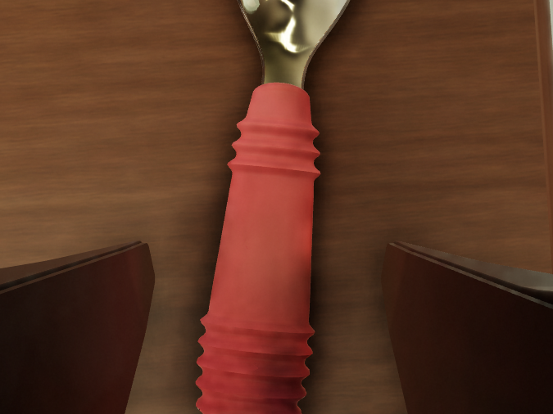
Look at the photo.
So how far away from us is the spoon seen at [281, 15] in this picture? 0.128 m
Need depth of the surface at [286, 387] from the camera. 0.125 m
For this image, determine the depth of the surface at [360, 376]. 0.138 m
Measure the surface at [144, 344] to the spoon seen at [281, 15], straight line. 0.078 m
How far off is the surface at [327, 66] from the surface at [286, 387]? 0.069 m
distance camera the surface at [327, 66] 0.136 m
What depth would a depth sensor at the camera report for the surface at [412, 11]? 0.135 m
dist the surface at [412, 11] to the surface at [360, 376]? 0.082 m
